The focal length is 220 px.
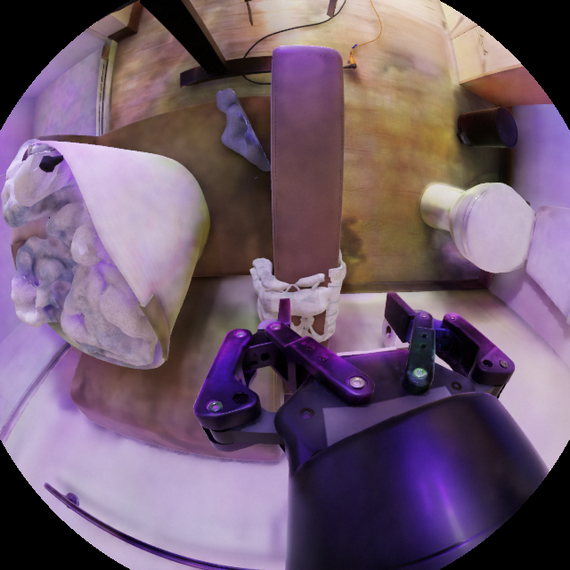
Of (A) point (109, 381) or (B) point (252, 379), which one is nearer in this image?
(B) point (252, 379)

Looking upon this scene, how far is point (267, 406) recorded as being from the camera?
36.7 centimetres

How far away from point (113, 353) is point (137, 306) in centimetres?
14.8

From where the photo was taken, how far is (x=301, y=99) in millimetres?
224

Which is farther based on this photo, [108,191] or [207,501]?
[207,501]

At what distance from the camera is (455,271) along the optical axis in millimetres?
1122

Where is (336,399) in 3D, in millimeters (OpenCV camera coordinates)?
(18, 41, 71)

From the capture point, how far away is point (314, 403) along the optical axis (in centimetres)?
7.0

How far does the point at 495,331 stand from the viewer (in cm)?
69.7

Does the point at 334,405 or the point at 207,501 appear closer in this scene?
the point at 334,405

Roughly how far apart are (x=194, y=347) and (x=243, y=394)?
0.417 meters

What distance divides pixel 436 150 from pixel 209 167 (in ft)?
3.562

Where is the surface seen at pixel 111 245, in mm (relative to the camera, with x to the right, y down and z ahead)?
(-204, -47, 205)

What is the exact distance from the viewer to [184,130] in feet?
1.385

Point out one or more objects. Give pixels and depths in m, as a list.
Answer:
- grey blue rag [233, 137]: 0.415 m
- white laundry basket [144, 221]: 0.276 m
- black pedal bin [475, 131]: 0.619 m

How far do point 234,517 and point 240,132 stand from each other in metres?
0.815

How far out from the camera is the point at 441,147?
0.792 metres

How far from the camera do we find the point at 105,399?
1.122 ft
